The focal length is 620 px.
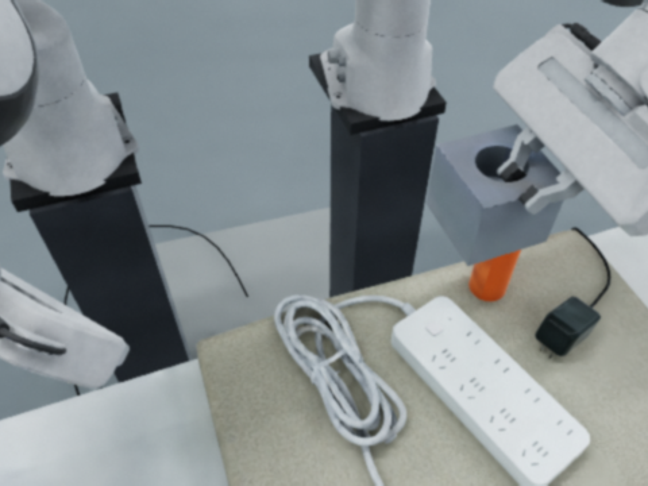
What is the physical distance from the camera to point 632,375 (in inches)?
26.14

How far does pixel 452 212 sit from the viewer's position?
22.88 inches

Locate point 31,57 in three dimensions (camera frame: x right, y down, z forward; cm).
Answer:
(-15.4, -9.8, 33.3)

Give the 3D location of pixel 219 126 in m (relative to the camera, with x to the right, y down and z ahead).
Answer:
(-0.367, -0.411, 2.193)

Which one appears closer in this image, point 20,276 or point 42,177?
point 42,177

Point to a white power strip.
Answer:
(492, 389)

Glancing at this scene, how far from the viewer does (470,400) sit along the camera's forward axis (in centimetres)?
61.8

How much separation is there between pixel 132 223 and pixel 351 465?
1.758 ft

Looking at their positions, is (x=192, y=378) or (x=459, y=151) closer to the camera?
(x=459, y=151)

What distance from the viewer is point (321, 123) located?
220.5 cm

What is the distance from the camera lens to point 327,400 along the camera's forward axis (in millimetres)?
616

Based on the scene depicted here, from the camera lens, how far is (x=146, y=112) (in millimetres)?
2241

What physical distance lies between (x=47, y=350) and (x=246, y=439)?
0.303 m

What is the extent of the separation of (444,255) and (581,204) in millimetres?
514

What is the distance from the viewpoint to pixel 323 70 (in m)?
1.069

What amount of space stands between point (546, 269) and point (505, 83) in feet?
0.966

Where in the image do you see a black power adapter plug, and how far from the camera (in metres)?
[562,330], 0.642 metres

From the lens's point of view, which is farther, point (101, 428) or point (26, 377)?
point (26, 377)

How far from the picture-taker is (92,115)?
2.779 ft
